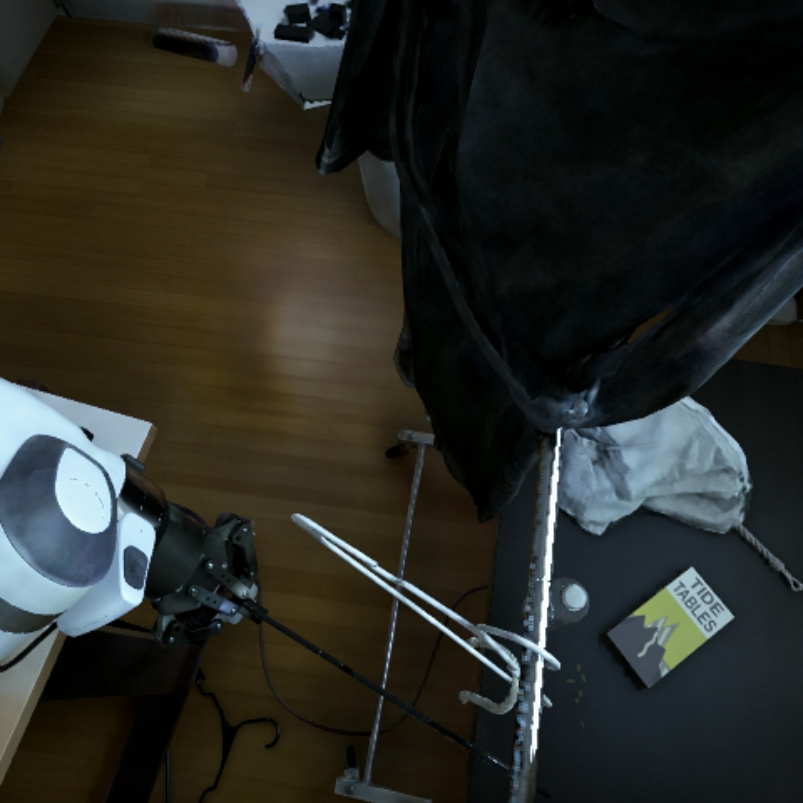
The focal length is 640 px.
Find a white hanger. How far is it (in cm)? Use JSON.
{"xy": [313, 527], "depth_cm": 68.2}
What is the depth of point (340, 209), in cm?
184.9
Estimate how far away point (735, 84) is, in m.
0.392
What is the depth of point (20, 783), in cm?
128.0
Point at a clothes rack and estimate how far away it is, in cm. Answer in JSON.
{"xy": [532, 611], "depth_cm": 58.4}
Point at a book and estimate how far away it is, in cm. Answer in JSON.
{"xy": [663, 631], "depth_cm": 95.1}
